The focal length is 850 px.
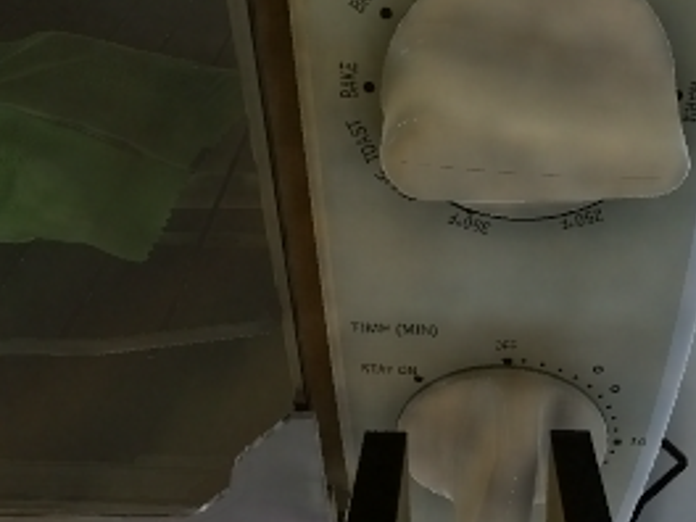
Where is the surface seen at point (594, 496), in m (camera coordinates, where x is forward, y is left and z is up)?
(0.127, -0.037, -0.035)

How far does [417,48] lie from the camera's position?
0.108m

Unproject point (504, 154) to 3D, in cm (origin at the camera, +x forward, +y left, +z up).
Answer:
(9.7, -1.9, 1.3)

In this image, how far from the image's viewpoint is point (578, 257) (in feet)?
0.428

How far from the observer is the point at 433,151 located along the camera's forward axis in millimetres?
98

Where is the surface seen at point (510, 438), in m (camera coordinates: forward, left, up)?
(0.137, -0.027, -0.028)

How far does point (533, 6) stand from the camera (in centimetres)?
10.3

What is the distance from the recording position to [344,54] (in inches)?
4.54

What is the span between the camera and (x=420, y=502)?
0.180 metres

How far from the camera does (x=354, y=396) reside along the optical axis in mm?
159

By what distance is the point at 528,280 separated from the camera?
0.135 metres

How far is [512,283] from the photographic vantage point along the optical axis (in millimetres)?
136
